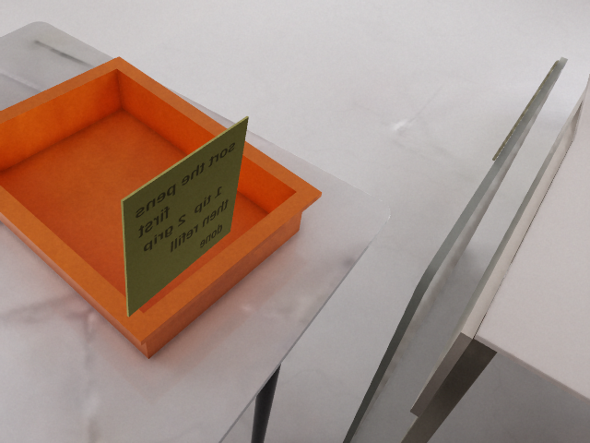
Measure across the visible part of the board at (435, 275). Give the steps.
Actual size: about 82.0 cm
Endpoints: (361, 402), (564, 58)
Size in pixels = sqrt((564 - 361)^2 + (402 - 58)^2) = 399 px
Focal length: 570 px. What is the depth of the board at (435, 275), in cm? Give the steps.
Distance from the camera = focal length * actual size / size in pixels = 570 * 82.0 / 399 = 117.1 cm
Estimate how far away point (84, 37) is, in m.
2.249
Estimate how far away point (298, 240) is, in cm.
73.5
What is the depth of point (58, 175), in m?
0.757
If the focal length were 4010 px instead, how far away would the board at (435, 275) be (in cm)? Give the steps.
Distance from the camera = focal length * actual size / size in pixels = 4010 * 82.0 / 399 = 824.1 cm
